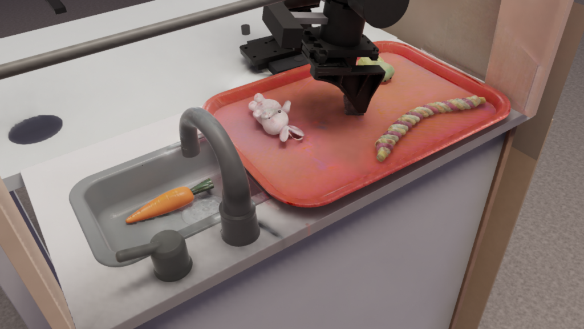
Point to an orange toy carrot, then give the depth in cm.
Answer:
[182,197], 66.7 cm

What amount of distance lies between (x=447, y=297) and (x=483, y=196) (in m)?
0.269

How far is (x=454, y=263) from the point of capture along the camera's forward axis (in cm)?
91.3

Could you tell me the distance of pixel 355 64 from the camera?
2.379 ft

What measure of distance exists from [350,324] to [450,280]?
265 millimetres

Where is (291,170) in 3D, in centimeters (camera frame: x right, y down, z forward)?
(-0.1, 0.8, 63.7)

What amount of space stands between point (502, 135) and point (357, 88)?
0.257m

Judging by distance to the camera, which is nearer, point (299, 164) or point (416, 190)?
point (299, 164)

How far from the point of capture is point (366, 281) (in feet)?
2.465

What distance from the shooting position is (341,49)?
0.625 meters

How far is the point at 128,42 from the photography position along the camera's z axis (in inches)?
13.55

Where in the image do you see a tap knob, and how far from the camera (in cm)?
[169,249], 49.0 cm

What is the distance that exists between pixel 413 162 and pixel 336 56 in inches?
6.62

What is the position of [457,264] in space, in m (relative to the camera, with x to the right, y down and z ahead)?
(0.317, 0.191, 0.927)

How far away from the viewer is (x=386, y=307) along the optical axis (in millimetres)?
844

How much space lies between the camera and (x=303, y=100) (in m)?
0.770

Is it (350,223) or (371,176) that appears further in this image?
(350,223)

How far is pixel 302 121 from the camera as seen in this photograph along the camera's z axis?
2.375 feet

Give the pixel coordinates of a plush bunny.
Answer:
(271,121)

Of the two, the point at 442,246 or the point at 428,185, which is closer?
the point at 428,185
